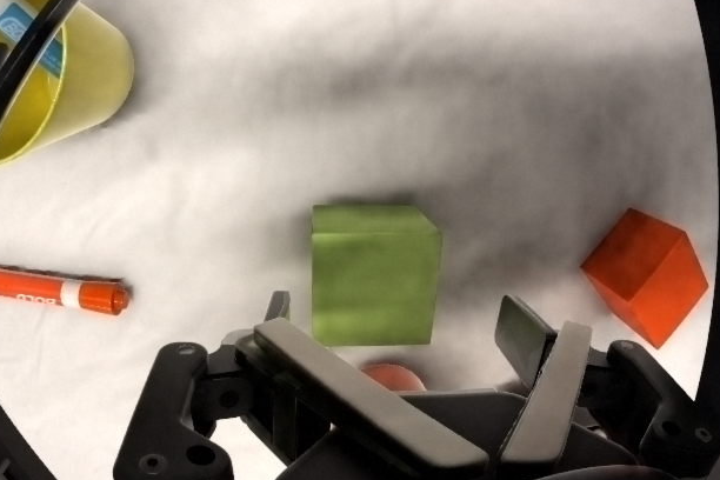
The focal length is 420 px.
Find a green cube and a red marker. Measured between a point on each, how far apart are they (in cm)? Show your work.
Green cube: at (370, 250), depth ≈ 17.1 cm
Red marker: at (61, 286), depth ≈ 21.5 cm
Gap across the image ≈ 17.3 cm
Depth gap = 21.5 - 17.1 = 4.4 cm
Straight-line distance = √(gap across the image² + depth gap²) = √(17.3² + 4.4²) = 17.9 cm
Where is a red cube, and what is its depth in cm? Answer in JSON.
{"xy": [653, 257], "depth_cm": 18.3}
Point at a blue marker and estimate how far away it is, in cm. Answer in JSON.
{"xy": [17, 14], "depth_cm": 11.3}
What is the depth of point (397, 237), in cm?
17.0
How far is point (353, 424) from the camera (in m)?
0.081
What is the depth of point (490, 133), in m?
0.207
